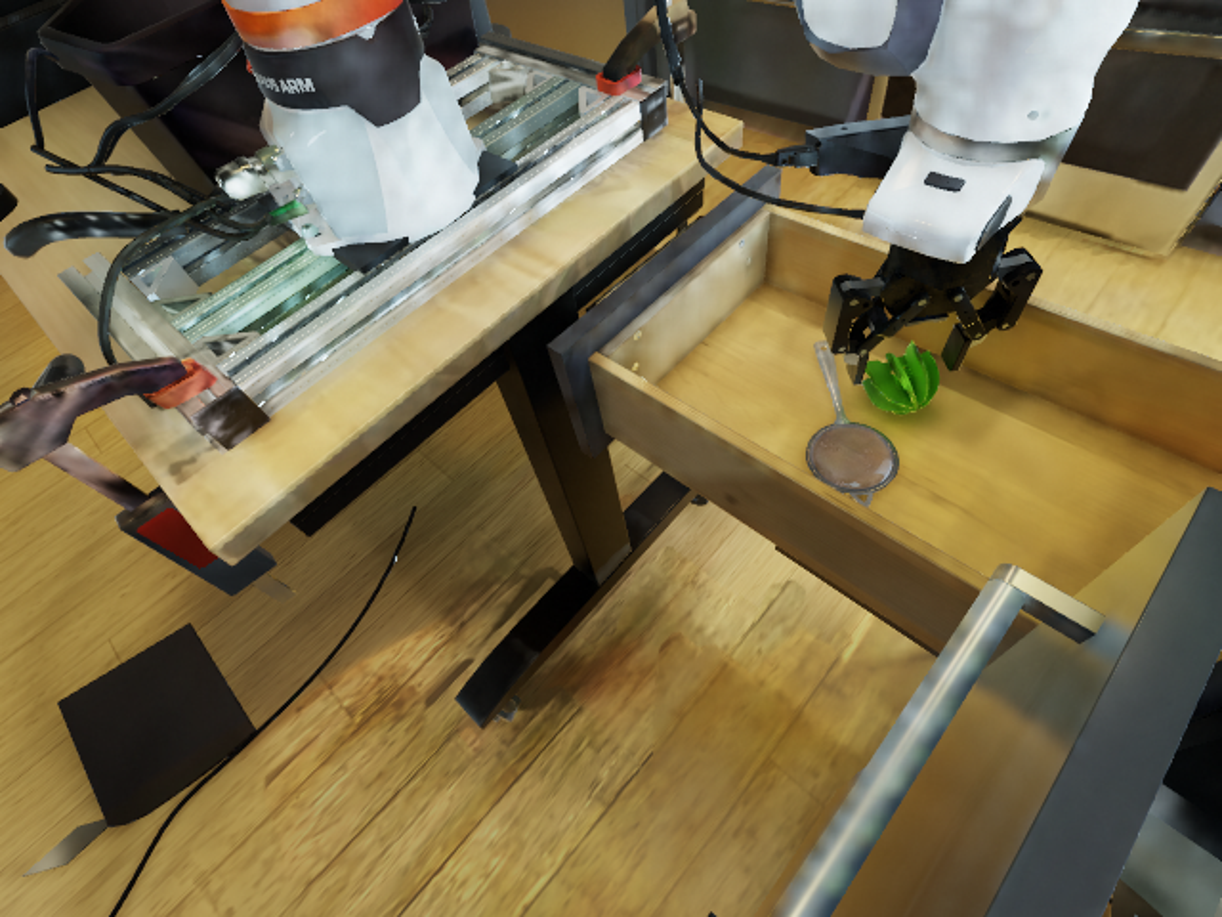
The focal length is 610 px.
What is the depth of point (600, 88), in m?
0.59
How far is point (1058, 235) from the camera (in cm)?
151.6
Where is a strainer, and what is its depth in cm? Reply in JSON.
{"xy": [839, 467], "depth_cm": 51.4}
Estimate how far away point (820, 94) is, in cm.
168.5
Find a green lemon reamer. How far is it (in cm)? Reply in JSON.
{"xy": [917, 379], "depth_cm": 51.9}
